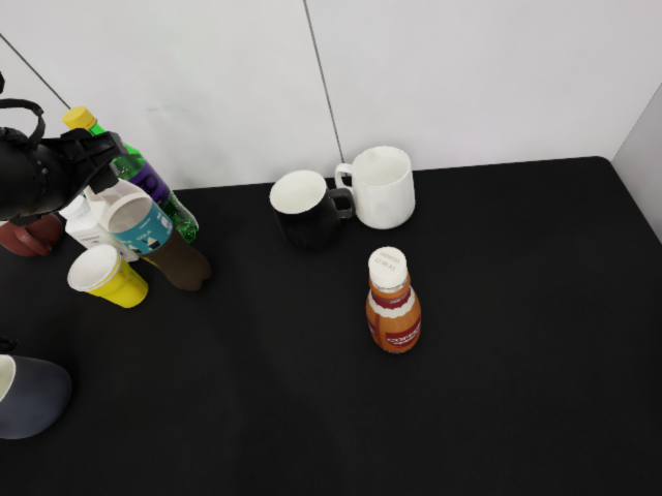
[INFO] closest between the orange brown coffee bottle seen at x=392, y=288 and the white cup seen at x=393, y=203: the orange brown coffee bottle
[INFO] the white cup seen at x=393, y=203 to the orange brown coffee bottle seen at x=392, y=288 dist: 20.4 centimeters
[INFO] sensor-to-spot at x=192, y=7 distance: 40.1 centimeters
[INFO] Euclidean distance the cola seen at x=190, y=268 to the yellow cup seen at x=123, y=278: 9.8 centimeters
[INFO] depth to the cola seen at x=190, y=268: 48.9 centimeters
